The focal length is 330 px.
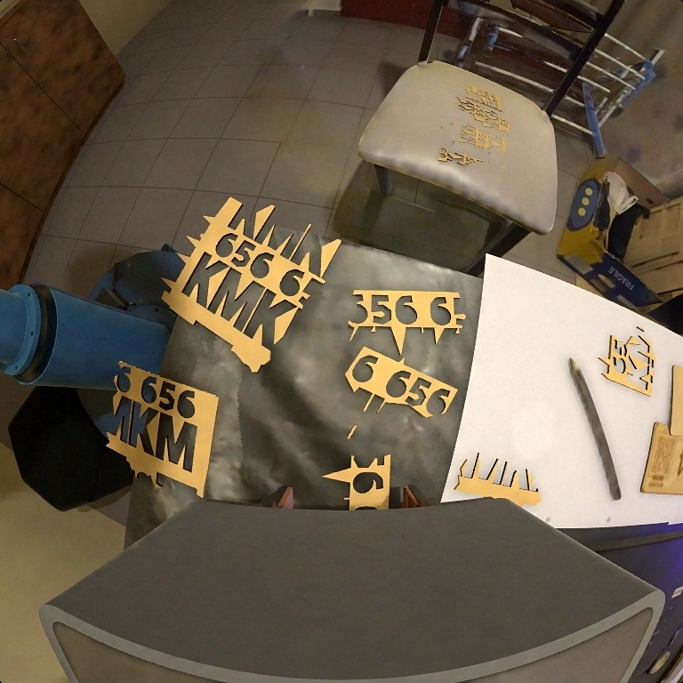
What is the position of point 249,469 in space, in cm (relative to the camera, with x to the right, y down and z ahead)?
(-6.4, 8.9, 21.4)

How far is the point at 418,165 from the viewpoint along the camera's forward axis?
0.586m

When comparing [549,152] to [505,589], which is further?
[549,152]

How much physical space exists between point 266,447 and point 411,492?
102 millimetres

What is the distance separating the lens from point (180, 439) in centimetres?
21.7

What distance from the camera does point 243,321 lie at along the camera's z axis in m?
0.228

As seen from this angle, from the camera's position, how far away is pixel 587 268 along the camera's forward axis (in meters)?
0.974

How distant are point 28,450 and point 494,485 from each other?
1.145 metres

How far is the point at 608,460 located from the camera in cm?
20.3

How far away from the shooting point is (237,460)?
21.5 cm

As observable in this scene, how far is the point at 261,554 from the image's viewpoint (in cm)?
7.5

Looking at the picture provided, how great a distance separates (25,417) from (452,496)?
1.108 m

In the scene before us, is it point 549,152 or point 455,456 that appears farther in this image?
point 549,152

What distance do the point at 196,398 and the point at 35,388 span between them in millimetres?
900

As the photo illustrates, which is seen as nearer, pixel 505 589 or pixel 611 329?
pixel 505 589

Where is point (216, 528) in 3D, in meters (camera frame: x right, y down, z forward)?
(-0.040, 0.059, 0.089)

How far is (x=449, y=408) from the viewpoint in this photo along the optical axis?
0.219m
